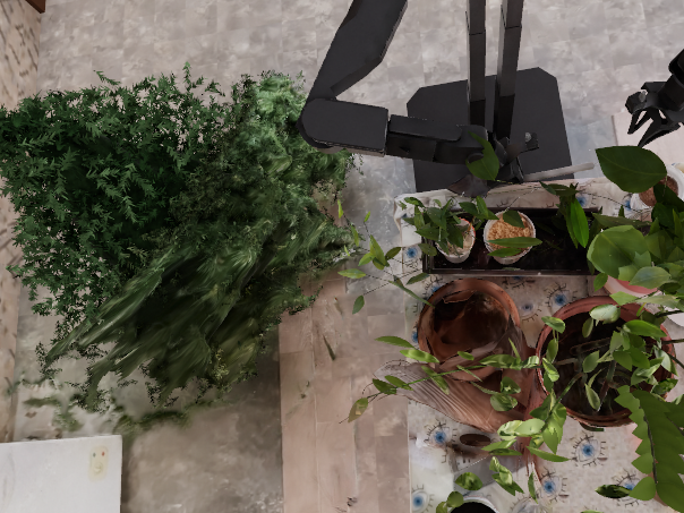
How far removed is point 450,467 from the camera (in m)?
1.081

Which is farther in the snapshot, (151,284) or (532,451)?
(151,284)

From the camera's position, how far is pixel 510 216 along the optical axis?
0.941 metres

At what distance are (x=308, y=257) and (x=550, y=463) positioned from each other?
1.280 m

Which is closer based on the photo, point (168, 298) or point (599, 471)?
point (599, 471)

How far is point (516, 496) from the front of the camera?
101.9 centimetres

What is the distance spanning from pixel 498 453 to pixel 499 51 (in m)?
1.162

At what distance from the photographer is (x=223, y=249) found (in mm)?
1589

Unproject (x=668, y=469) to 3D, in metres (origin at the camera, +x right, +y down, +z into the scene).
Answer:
(0.380, 0.246, 0.486)

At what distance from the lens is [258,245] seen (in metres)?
1.569

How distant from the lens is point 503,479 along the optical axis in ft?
2.881

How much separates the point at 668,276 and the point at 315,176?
1500 millimetres

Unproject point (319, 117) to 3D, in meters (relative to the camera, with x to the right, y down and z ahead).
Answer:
(-0.036, -0.267, 1.006)

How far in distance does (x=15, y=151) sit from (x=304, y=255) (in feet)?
3.058

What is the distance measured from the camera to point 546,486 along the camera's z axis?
3.306ft

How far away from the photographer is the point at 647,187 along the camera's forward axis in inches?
35.19

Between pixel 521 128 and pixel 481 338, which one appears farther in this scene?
pixel 521 128
